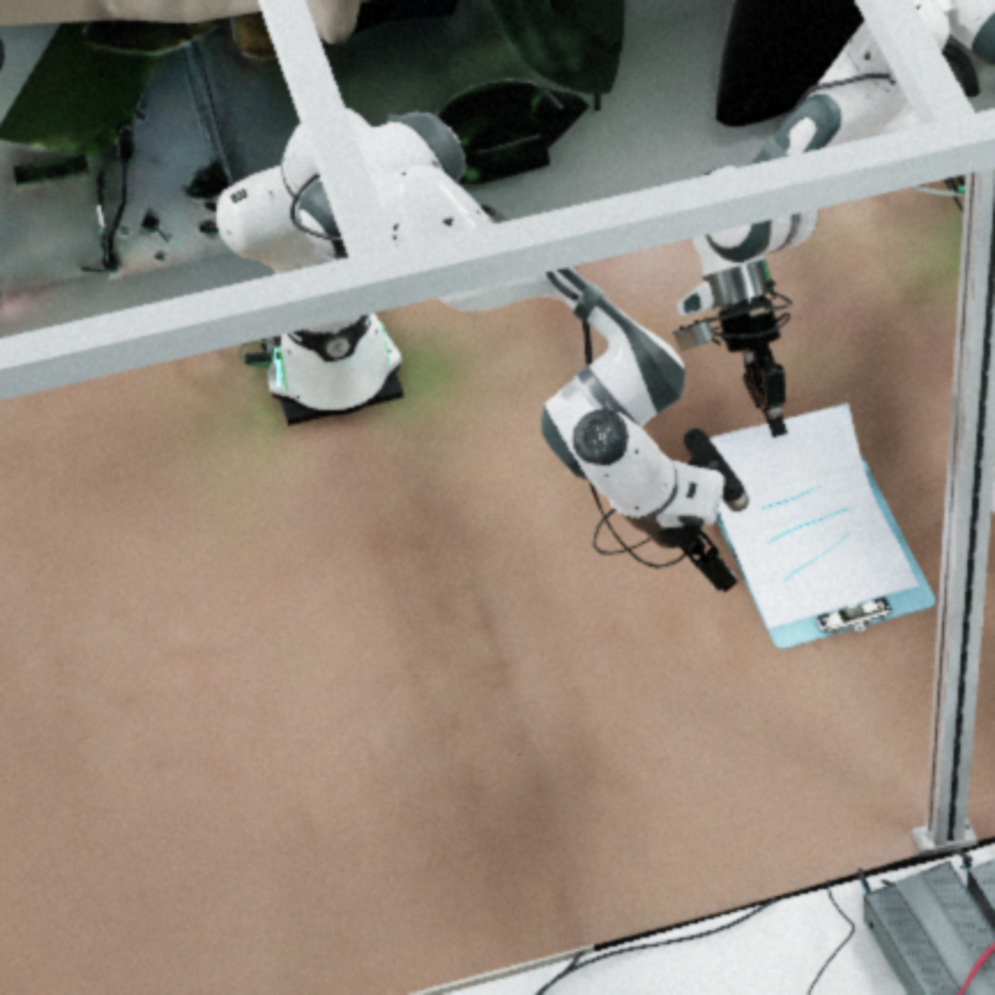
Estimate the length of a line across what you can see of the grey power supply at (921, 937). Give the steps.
Actual size ≈ 12.5 cm
Opposite edges: (887, 958), (976, 905)
Size in the image = sqrt((976 - 887)^2 + (958 - 905)^2) = 104 px
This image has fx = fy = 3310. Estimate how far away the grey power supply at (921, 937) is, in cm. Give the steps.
Distance = focal length * actual size / size in the image = 3310 * 12.5 / 104 = 397.8 cm
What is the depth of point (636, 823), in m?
4.134
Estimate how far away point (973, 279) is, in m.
3.363
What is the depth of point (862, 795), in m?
4.156
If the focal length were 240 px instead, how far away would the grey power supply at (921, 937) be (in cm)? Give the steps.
Distance = focal length * actual size / size in the image = 240 * 12.5 / 104 = 28.8 cm
